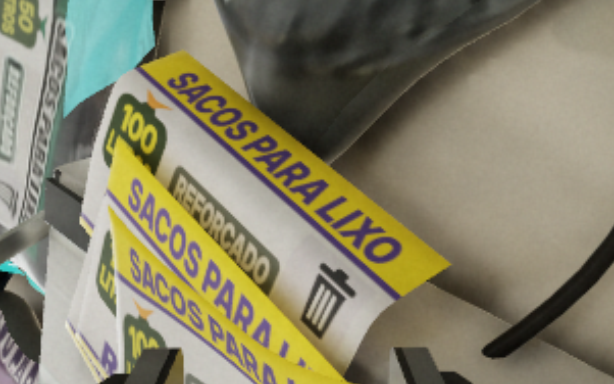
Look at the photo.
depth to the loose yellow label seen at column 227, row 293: 240 millimeters
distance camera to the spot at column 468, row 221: 258 millimeters
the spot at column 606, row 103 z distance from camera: 218 millimeters
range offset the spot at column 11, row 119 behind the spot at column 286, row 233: 191 millimeters
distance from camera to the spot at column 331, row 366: 208 millimeters
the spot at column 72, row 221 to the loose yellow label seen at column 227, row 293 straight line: 122 millimeters
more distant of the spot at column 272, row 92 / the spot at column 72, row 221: The spot at column 72, row 221
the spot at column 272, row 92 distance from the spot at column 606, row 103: 110 millimeters
